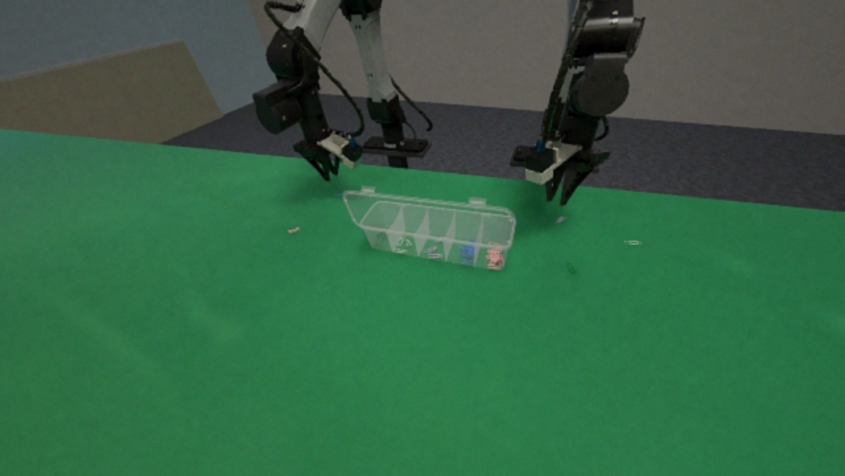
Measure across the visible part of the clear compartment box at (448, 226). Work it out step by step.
True size: about 27.8 cm
Edge pixels: (347, 209), (513, 238)
Size in pixels = sqrt((513 - 347)^2 + (238 - 209)^2) = 169 px
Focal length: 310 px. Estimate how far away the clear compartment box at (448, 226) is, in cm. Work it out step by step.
Distance = focal length * true size / size in pixels = 310 * 27.8 / 169 = 51.0 cm
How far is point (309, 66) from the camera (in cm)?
56.0
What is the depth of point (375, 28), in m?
0.711
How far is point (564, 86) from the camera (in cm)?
65.5
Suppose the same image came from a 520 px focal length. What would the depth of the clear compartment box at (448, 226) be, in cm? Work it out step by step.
Distance = focal length * true size / size in pixels = 520 * 27.8 / 169 = 85.5 cm
